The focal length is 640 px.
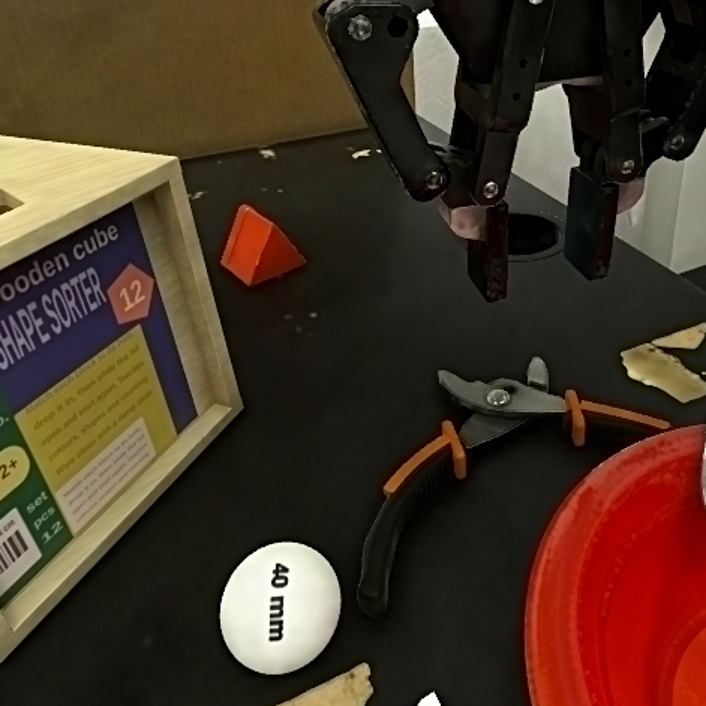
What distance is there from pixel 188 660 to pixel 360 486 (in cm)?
9.1

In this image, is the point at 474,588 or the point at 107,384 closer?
the point at 474,588

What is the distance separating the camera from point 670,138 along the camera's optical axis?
0.19 m

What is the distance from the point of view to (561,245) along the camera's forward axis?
1.478 feet

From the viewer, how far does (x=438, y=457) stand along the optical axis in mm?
290

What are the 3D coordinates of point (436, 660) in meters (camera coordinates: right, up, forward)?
(0.030, -0.105, 0.236)

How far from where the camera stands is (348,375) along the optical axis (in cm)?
36.6

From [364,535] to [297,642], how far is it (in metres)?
0.07

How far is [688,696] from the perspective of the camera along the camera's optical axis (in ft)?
0.69

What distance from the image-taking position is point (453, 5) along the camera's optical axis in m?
0.16

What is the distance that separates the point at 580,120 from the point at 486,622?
0.595ft

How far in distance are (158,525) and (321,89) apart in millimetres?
514

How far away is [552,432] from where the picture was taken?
0.31 metres

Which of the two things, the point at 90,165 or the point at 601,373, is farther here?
the point at 601,373

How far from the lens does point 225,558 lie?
0.28 m

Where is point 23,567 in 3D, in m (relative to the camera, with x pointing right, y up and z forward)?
(-0.121, -0.078, 0.273)

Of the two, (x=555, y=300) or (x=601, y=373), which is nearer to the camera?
(x=601, y=373)
